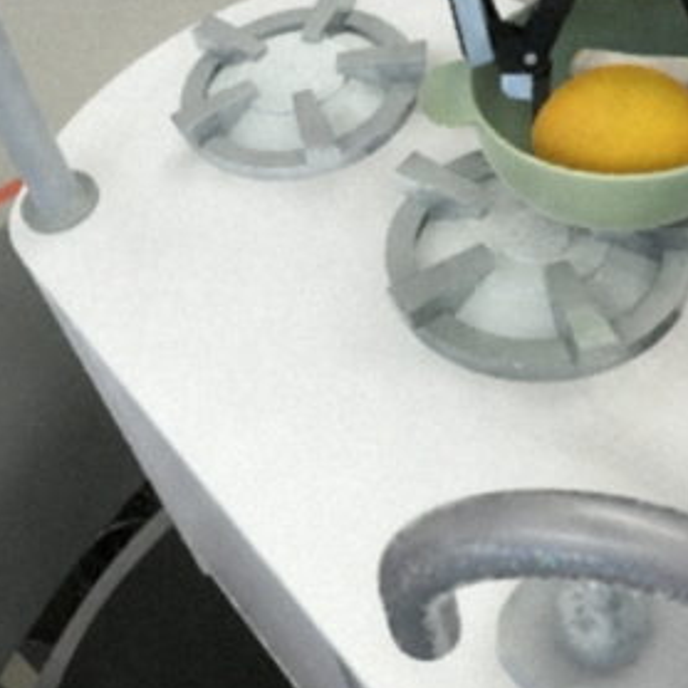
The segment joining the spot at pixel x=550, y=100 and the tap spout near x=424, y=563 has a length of 22.9 centimetres.
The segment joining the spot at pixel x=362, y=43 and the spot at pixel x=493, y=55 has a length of 18.4 centimetres.
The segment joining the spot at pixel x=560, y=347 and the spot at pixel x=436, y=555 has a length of 20.9 centimetres.
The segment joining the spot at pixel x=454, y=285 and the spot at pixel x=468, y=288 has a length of 1.0 centimetres.
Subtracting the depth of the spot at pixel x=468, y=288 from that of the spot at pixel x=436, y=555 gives -21.1 centimetres.
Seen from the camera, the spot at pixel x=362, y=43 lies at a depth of 58.4 centimetres.
